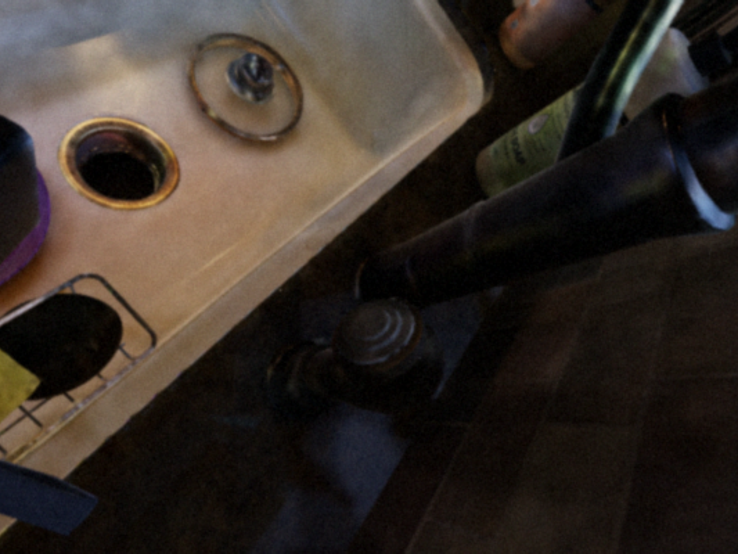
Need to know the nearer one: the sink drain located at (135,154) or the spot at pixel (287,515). spot at pixel (287,515)
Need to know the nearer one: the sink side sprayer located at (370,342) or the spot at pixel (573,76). sink side sprayer located at (370,342)
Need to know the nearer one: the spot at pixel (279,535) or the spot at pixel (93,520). spot at pixel (93,520)
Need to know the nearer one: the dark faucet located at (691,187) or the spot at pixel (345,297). dark faucet located at (691,187)
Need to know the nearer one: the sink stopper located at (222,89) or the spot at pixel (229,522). spot at pixel (229,522)
